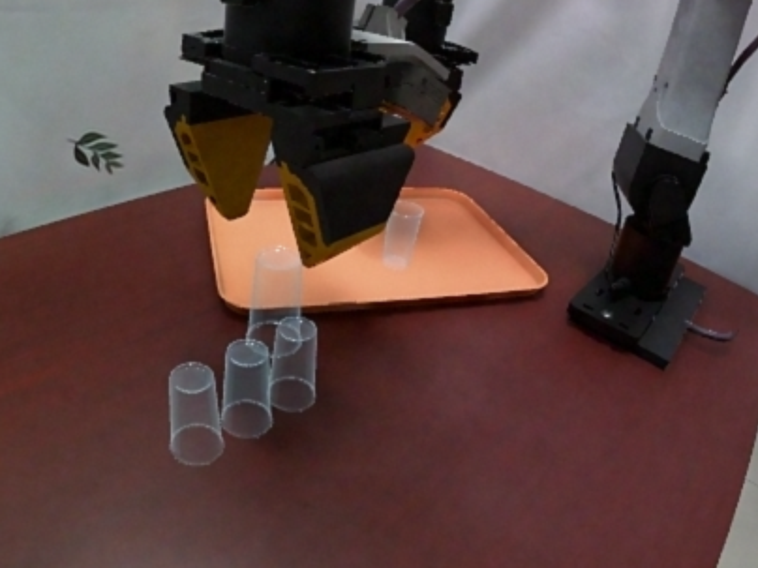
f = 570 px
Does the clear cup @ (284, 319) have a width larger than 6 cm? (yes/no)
No.
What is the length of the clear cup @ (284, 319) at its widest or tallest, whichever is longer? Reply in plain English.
The estimate for the length of the clear cup @ (284, 319) is 6.1 cm.
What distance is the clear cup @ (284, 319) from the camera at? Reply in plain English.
From where the picture was taken, the clear cup @ (284, 319) is about 30.0 cm away.
